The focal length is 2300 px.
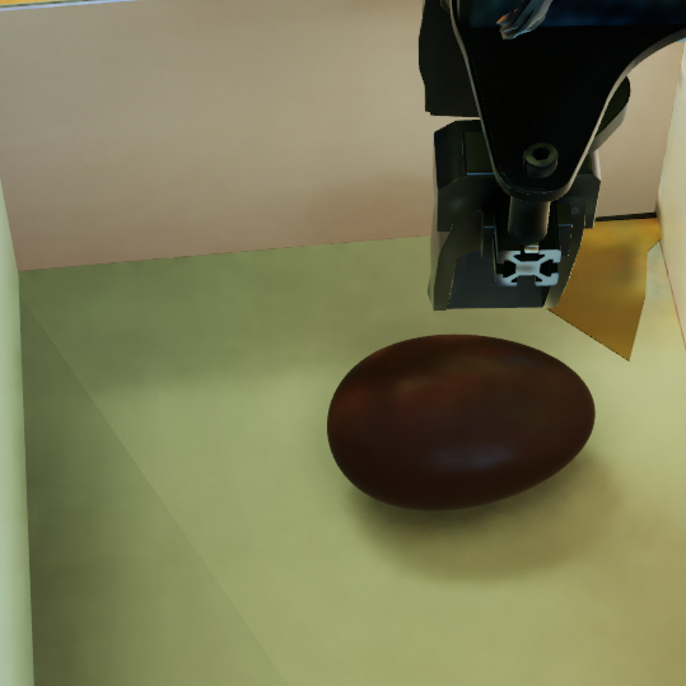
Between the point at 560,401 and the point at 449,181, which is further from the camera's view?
the point at 560,401

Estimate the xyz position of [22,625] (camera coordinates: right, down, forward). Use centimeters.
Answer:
(-6.8, 6.0, 49.0)

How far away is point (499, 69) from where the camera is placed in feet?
1.28

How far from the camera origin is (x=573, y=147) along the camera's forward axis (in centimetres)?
38.1

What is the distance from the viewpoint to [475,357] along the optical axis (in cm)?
50.9

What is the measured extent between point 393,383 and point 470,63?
128 millimetres

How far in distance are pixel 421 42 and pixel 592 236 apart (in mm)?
142

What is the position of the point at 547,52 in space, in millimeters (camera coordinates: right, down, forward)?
(35, -50, 393)

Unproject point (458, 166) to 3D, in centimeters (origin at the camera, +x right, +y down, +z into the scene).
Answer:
(2.0, -3.1, 39.7)

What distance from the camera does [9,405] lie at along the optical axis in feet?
1.67

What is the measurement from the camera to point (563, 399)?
51.2 centimetres

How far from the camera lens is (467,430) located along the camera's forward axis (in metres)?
0.50

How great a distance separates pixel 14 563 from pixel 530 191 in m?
0.16

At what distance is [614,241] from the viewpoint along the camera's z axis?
22.75 inches

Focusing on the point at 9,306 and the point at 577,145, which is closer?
the point at 577,145

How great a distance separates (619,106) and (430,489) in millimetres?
136

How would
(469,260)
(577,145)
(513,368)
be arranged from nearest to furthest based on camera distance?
(577,145)
(469,260)
(513,368)

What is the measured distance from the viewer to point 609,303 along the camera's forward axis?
0.57 meters

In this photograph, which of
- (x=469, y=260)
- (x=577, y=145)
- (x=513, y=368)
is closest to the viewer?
(x=577, y=145)

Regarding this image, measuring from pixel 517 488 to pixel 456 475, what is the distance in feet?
0.06

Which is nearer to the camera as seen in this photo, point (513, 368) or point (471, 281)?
point (471, 281)

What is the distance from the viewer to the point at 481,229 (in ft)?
1.33

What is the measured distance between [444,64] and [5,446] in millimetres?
125
